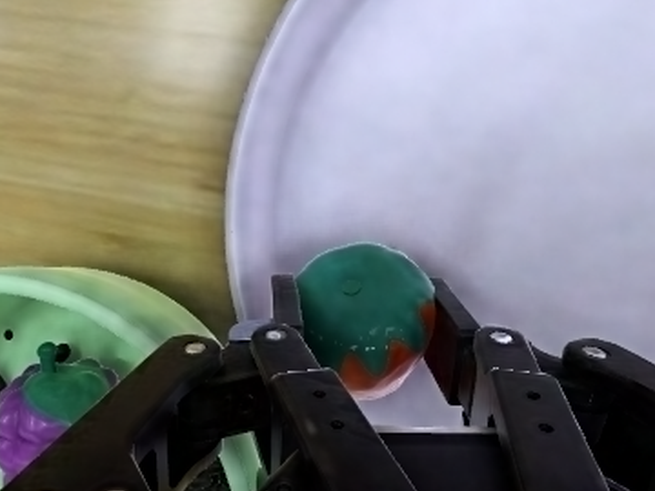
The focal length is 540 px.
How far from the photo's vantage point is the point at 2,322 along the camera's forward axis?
0.213 m

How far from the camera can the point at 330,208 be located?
0.187 m

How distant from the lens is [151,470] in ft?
0.327

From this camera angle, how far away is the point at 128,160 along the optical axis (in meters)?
0.195

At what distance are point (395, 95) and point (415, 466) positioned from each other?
12.0cm

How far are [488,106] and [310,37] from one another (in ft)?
0.195

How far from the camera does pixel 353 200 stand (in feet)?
0.609

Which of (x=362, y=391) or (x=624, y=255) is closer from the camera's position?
(x=362, y=391)

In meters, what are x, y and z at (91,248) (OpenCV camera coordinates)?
(-0.093, 0.001, 0.204)

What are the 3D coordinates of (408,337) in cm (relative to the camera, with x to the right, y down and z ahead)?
(2.0, 2.4, 14.6)

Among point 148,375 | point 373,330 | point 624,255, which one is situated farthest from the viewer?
point 624,255

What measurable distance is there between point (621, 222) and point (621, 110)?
34 millimetres

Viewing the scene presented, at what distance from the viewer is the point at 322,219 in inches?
7.41

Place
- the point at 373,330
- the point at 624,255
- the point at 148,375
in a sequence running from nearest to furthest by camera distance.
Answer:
the point at 148,375, the point at 373,330, the point at 624,255

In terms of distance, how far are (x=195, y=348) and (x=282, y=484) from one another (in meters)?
0.042

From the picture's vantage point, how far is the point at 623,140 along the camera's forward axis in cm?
17.3

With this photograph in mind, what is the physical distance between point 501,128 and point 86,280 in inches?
5.39

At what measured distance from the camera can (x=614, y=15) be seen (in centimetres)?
16.6

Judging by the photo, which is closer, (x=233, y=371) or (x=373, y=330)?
(x=233, y=371)

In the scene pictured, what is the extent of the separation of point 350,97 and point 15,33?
127mm

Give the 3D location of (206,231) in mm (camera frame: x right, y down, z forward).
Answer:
(-46, -5, 197)

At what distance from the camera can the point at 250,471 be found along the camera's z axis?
0.159 metres
